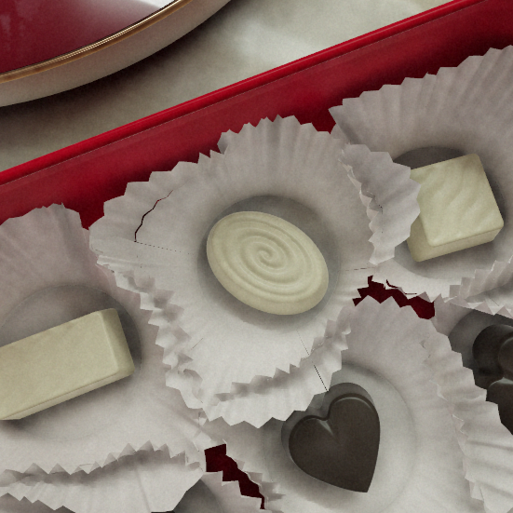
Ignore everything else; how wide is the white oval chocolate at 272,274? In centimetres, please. 3.7 centimeters
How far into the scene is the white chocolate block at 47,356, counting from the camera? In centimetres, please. 13.5 centimeters
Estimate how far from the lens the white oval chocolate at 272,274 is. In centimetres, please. 14.0 centimeters
